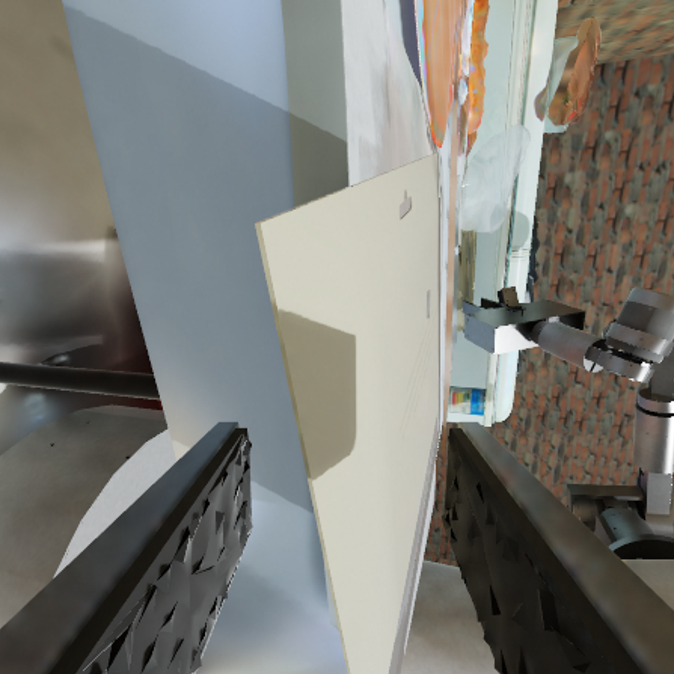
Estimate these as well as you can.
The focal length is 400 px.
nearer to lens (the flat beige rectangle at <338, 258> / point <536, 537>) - point <536, 537>
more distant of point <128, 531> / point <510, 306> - point <510, 306>
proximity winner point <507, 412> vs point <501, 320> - point <501, 320>
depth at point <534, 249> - 107.5 cm
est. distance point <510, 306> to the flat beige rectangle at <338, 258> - 63.8 cm
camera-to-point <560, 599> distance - 3.5 cm
